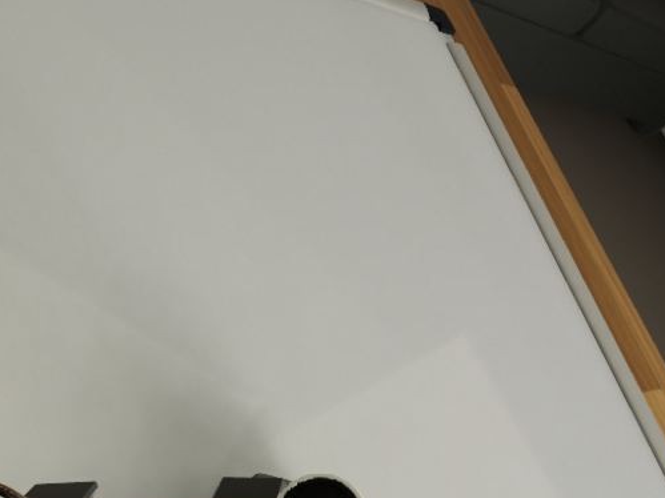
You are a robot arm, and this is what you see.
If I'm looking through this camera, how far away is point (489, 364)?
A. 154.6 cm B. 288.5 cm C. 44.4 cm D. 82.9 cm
C
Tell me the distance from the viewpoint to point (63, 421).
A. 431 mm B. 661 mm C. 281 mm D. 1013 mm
C
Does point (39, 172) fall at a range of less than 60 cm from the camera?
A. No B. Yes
B
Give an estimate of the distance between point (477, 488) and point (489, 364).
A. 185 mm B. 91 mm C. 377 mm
B
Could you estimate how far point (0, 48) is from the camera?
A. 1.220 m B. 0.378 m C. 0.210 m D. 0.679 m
B
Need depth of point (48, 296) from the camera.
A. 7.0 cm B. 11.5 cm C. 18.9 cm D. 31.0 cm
D
